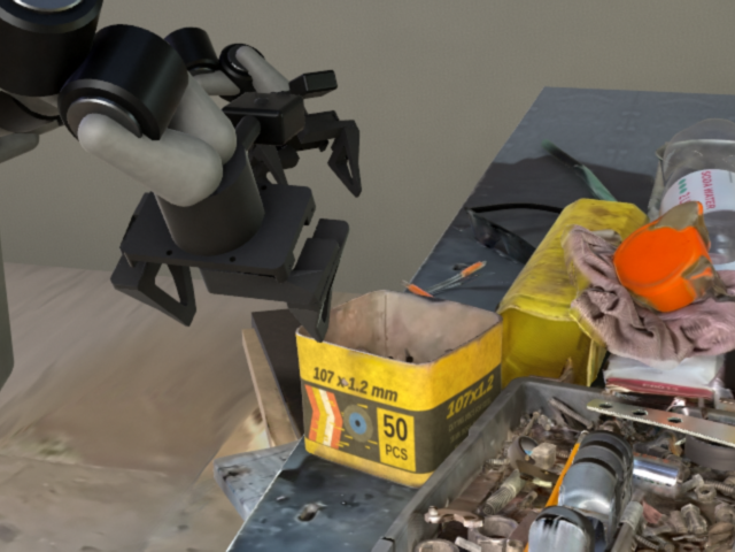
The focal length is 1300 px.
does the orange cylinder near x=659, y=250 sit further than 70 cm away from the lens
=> Yes
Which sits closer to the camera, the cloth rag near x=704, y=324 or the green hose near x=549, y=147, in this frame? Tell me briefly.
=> Closer: the cloth rag
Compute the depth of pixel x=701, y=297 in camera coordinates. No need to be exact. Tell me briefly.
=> Roughly 114 cm.
